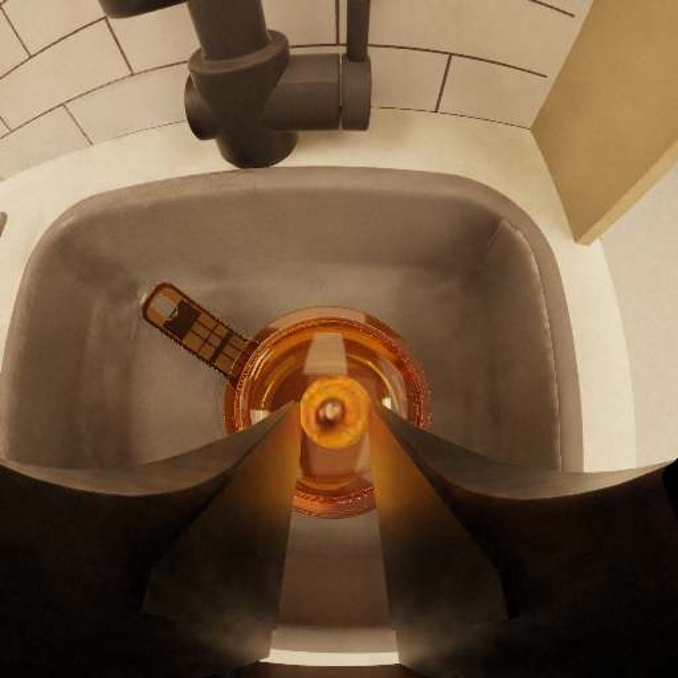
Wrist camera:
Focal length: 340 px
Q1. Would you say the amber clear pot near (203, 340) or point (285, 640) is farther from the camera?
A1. amber clear pot near (203, 340)

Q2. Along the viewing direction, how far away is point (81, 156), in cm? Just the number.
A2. 14.1

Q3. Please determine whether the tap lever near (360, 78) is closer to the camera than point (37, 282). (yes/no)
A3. Yes

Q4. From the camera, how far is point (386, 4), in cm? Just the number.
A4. 8.7

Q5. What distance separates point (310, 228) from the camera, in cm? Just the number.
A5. 14.7

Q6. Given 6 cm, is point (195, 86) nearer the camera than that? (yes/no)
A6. No

